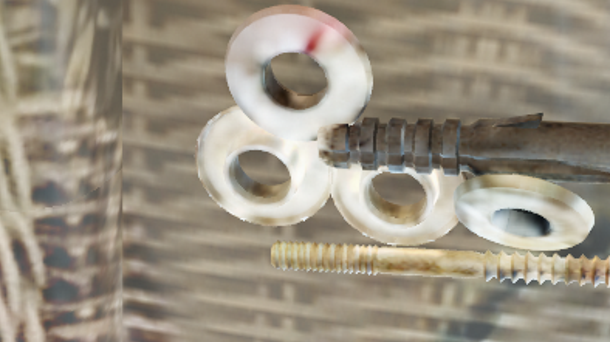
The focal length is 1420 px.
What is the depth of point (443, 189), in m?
0.246
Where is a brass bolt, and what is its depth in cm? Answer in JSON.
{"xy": [505, 268], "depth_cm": 25.1}
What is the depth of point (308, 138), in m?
0.238
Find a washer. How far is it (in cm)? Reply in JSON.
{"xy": [347, 81], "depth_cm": 23.0}
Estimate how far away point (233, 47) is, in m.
0.228
